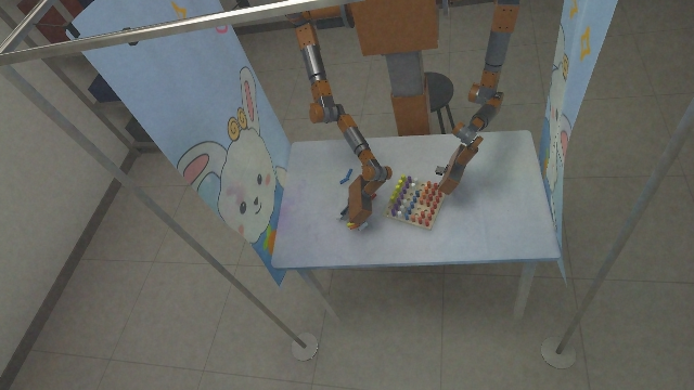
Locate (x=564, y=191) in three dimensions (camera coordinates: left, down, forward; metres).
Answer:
(-1.180, -0.021, 2.297)

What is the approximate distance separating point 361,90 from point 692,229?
7.032ft

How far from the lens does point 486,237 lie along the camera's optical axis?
4.738 feet

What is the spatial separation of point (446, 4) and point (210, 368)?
2004mm

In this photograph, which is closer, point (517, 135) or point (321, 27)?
point (321, 27)

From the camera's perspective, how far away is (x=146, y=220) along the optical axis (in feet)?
9.57

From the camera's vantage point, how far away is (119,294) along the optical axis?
8.552ft

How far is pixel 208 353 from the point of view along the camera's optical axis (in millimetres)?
2240

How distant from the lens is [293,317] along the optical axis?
224.4 cm

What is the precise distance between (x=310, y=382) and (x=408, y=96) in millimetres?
1402

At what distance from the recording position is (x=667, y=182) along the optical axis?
2.19m

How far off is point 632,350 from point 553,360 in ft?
1.06

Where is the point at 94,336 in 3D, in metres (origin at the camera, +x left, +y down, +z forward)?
(1.473, 0.827, 2.472)

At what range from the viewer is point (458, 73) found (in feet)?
9.95

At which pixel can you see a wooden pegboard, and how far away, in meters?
[409,191], 1.612 meters

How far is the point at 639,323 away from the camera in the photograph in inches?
72.66

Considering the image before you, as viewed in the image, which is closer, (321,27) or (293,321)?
(321,27)

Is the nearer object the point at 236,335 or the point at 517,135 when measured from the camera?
the point at 517,135
